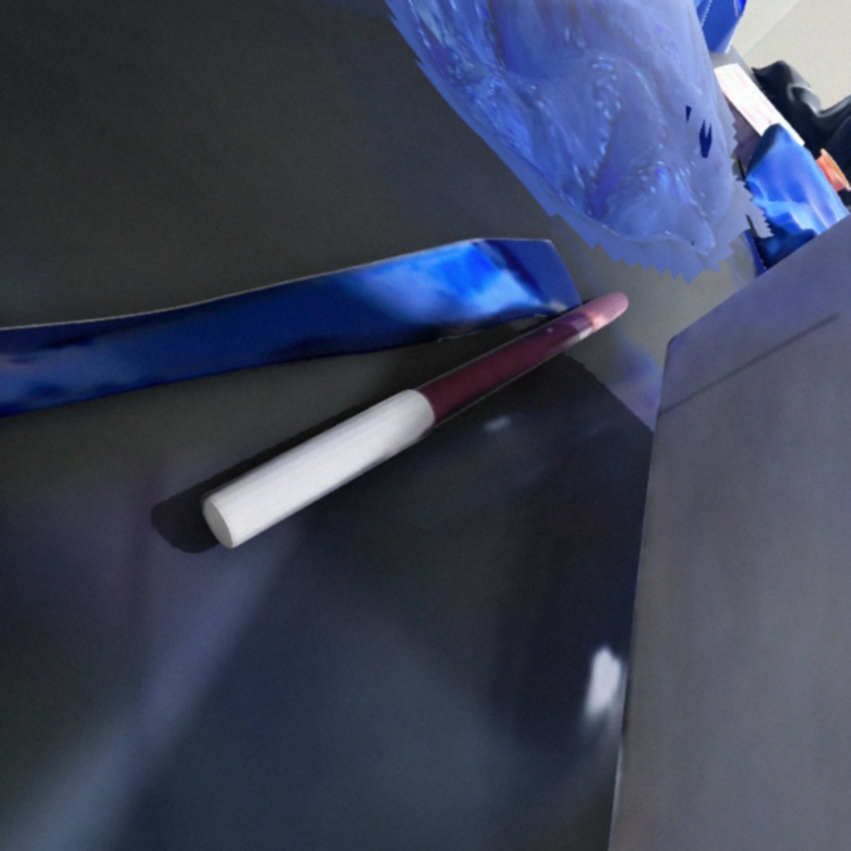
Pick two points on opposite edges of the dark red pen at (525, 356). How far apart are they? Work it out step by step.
Physical size ≈ 1.0 cm
Edge pixels: (516, 337), (532, 369)
Size in the image = sqrt((532 - 516)^2 + (369 - 337)^2) = 36 px
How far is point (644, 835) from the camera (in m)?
0.072
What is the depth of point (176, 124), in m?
0.111
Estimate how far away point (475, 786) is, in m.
0.092
